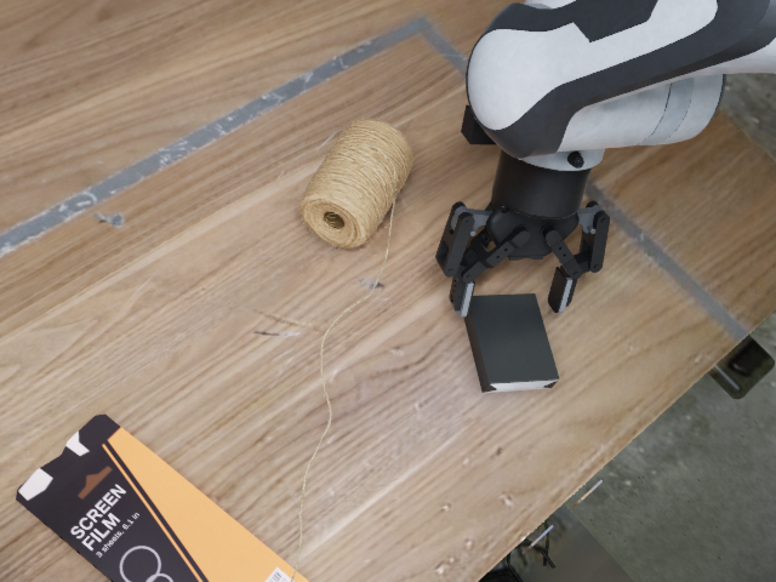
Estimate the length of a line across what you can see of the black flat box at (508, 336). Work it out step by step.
Actual size: about 9.1 cm
Edges: (498, 294), (521, 390)
Size in the image = sqrt((521 - 498)^2 + (390 - 294)^2) = 99 px
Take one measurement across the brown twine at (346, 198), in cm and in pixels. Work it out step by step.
Actual size: about 12.1 cm
Edges: (321, 238), (393, 126)
Size in the image = sqrt((393 - 321)^2 + (238 - 126)^2) = 133 px
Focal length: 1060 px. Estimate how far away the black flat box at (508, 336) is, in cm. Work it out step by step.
Depth = focal length * actual size / size in the image = 1060 * 9.1 / 99 = 97.4 cm
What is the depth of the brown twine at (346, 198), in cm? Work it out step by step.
Depth = focal length * actual size / size in the image = 1060 * 12.1 / 133 = 96.4 cm
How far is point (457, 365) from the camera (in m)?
0.934
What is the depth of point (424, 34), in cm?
113.7
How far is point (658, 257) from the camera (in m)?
1.057
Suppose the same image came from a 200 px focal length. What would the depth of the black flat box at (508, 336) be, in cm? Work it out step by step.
Depth = focal length * actual size / size in the image = 200 * 9.1 / 99 = 18.4 cm
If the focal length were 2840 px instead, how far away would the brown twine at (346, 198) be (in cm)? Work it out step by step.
Depth = focal length * actual size / size in the image = 2840 * 12.1 / 133 = 258.4 cm
